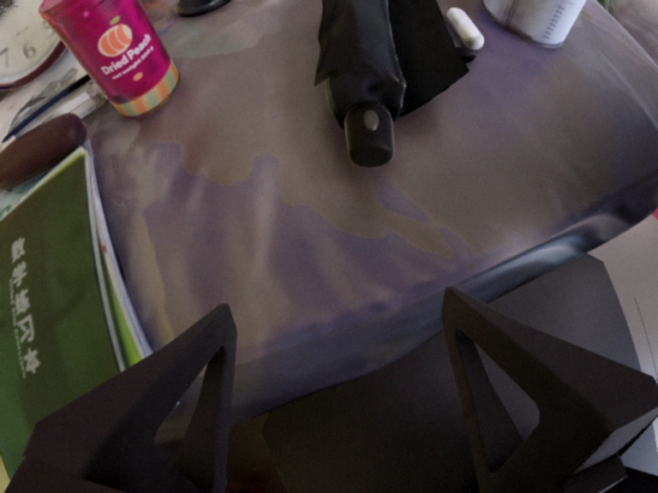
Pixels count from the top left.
The dark blue pencil at (28, 120) vs the book at (123, 329): is the first one nearer the camera?
=> No.
Determine whether the point at (272, 68) or the magenta snack can at (140, 53) is closer to the camera.
=> The closer one is the magenta snack can at (140, 53).
Which object, the point at (91, 121) or the point at (7, 390), has more distance to the camera?
=> It's the point at (91, 121).
Determine the distance from the magenta snack can at (140, 53) to the white small case at (469, 32).
=> Around 13.0 in.
the point at (437, 479) vs the point at (412, 126), which is further away
=> That's the point at (437, 479).
Is the white small case at (469, 32) less than 30 in from the camera?
=> Yes.
How far back from the lens is the black compact umbrella at (396, 38)?
=> Close to 11.0 in.
